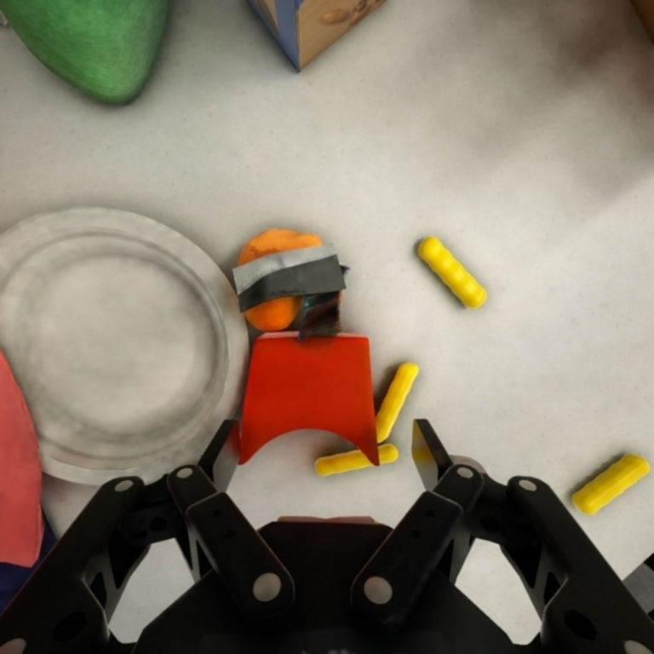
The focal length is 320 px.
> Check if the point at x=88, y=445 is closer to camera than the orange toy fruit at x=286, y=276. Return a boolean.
false
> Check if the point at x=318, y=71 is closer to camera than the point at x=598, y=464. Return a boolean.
true
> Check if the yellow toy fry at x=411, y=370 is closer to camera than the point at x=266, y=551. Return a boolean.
false
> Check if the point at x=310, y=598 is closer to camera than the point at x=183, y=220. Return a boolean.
true
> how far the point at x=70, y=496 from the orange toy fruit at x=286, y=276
20.2 cm
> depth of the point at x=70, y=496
20.3 cm
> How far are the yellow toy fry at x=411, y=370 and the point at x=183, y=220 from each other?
16.1 cm
